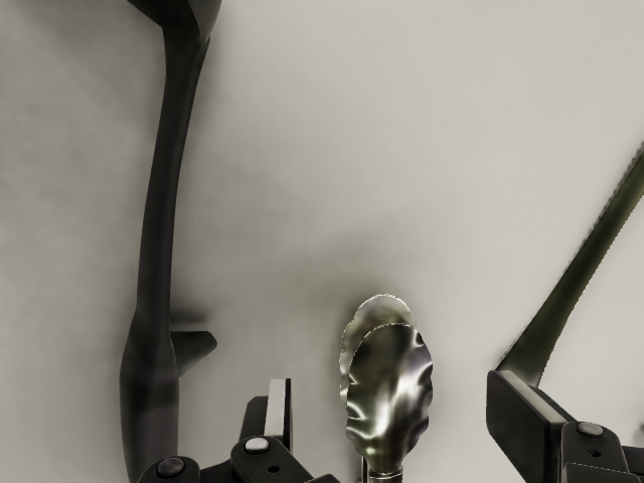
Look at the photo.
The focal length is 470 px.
> What's the range from the camera to the black plastic ladle at x=147, y=378? [centimeters]
17.6 cm.
> Estimate how far from the lens pixel x=572, y=285 is. [centimeters]
20.7 cm.
> how far between the black plastic ladle at x=147, y=378 and pixel x=150, y=395
[centimeters]
0.8 cm.
> am i right that pixel x=149, y=373 is further from camera than pixel x=304, y=475
Yes.
> How far does pixel x=568, y=314 lie from the point of view of this shot? [centimeters]
21.0 cm.
> What's the camera's distance to pixel x=354, y=390? [centimeters]
18.9 cm.
> Can you tell how far pixel x=150, y=395 is from the camera? [centimeters]
17.9 cm.
